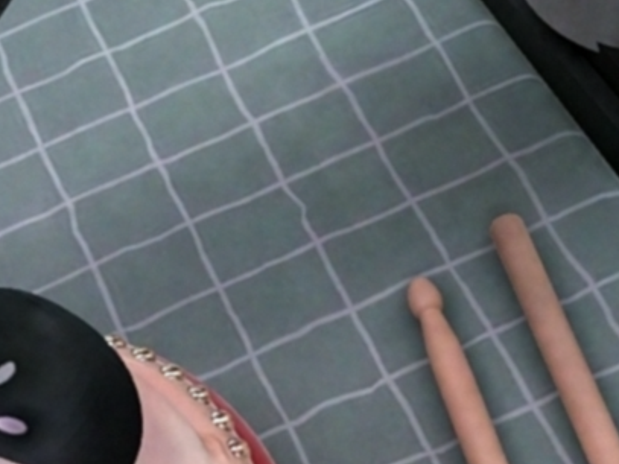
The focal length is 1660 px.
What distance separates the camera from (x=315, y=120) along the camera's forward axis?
79.1 cm

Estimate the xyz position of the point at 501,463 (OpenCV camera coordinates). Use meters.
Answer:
(0.076, 0.092, 0.666)

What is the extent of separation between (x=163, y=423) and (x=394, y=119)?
0.883ft

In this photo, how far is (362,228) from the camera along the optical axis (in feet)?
2.472

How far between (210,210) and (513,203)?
0.453 ft

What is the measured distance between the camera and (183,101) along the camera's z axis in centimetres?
80.9

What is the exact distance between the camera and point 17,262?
30.22 inches

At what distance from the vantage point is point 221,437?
0.566m

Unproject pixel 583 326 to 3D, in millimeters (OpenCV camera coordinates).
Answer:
(116, 40, 712)

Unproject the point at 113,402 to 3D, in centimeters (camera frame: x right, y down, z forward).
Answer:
(-6.1, 5.3, 51.3)

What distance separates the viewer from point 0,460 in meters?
0.493

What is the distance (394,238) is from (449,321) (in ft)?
0.166

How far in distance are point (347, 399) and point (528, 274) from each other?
0.093 m

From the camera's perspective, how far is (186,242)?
2.496 feet

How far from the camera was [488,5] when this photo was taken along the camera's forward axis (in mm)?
847

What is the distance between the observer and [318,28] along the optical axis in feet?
2.696

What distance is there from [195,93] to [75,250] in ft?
0.336
